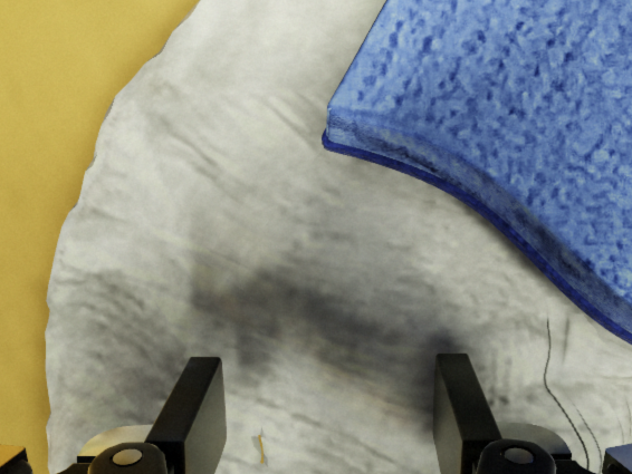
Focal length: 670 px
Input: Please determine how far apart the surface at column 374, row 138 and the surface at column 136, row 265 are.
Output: Approximately 7.5 centimetres
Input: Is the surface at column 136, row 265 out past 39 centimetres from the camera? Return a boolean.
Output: False
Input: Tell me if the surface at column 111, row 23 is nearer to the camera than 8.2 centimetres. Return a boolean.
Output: False
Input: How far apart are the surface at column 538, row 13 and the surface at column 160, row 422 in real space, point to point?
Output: Approximately 11.2 centimetres
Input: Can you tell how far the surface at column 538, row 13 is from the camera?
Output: Approximately 14.0 centimetres
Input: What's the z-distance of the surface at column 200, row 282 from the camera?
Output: Approximately 17.1 centimetres
